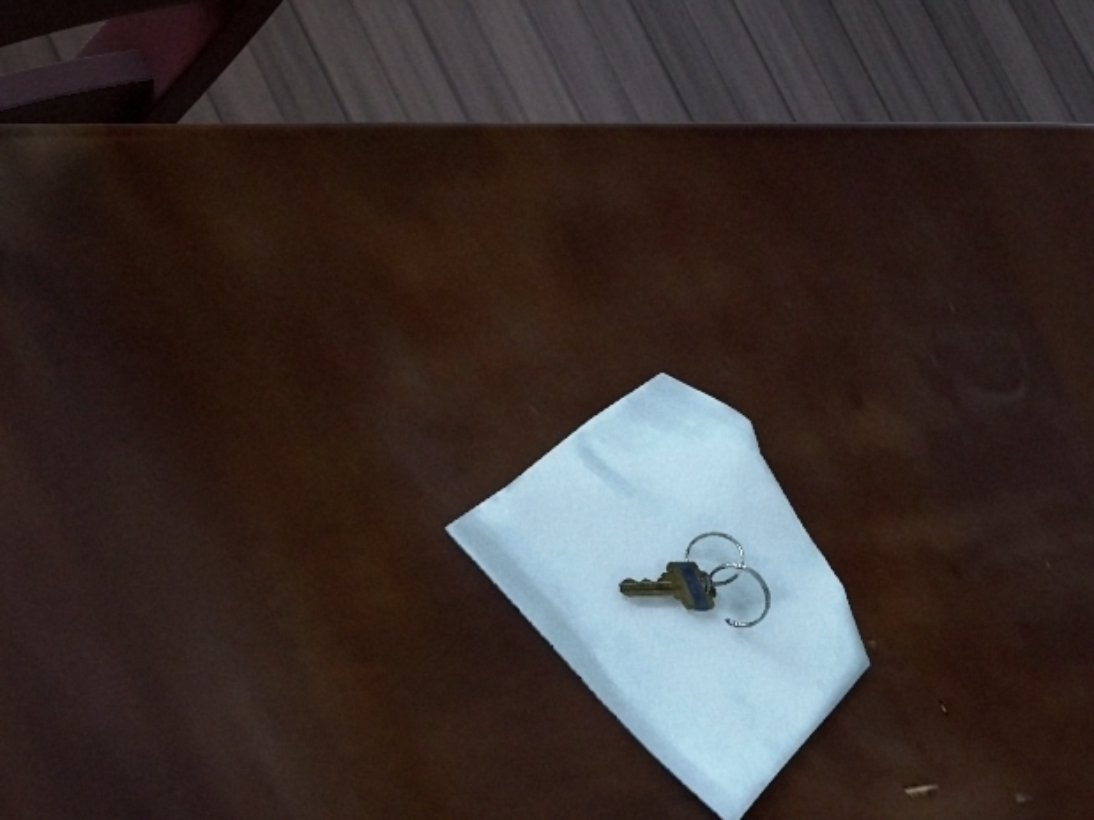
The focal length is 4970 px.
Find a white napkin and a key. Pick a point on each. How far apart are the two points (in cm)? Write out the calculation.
White napkin: at (566, 511), depth ≈ 182.7 cm
Key: at (688, 580), depth ≈ 184.9 cm
Offset across the image ≈ 5.1 cm
Depth offset = 184.9 − 182.7 = 2.2 cm
Distance = √(offset across the image² + depth offset²) = √(5.1² + 2.2²) = 5.6 cm
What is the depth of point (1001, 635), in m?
1.974
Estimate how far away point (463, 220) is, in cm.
188.4
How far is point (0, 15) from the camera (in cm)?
184.9
